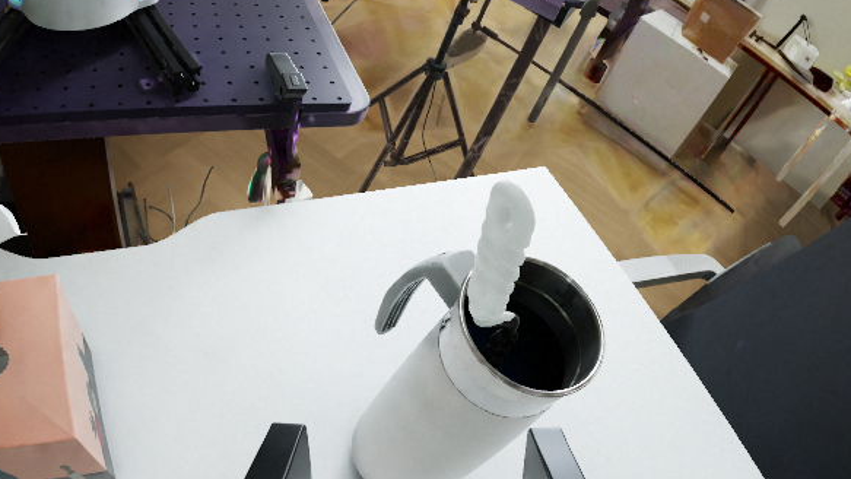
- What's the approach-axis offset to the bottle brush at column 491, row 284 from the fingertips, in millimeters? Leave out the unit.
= 96
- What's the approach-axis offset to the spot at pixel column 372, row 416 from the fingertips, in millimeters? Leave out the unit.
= 232
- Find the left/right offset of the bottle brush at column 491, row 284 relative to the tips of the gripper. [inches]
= right by 1.1
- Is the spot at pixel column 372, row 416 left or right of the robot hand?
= left
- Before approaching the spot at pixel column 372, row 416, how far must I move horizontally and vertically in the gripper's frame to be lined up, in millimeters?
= left by 34 and down by 128
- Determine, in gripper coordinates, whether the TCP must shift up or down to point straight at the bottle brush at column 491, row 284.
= up
